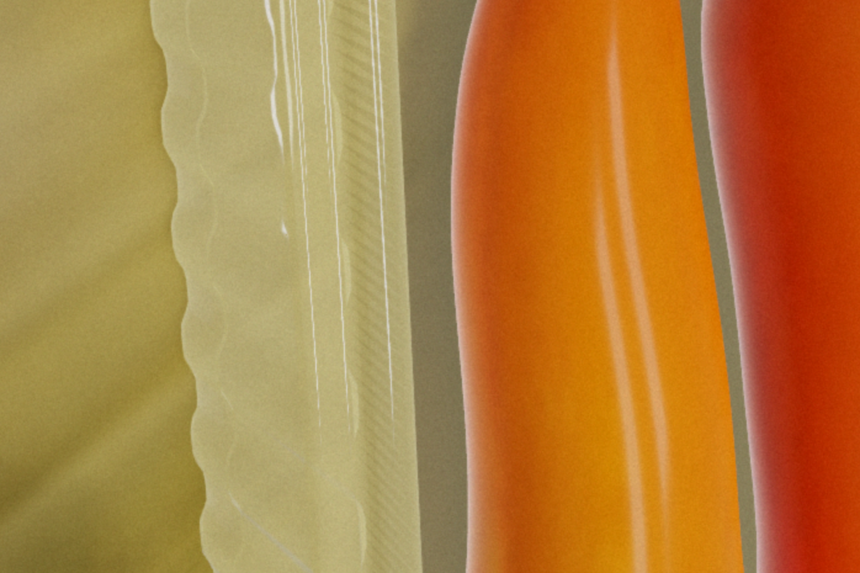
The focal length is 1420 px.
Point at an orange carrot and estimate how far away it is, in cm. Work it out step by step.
Position in the image: (548, 399)
Opposite edges: (452, 254), (709, 252)
Span in the image = sqrt((709 - 452)**2 + (254 - 252)**2) = 257 px
Actual span ~ 2.6 cm
Distance from the camera = focal length * actual span / span in the image = 1420 * 2.6 / 257 = 14.4 cm
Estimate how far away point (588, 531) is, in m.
0.14
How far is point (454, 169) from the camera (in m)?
0.15
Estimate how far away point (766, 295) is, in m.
0.17
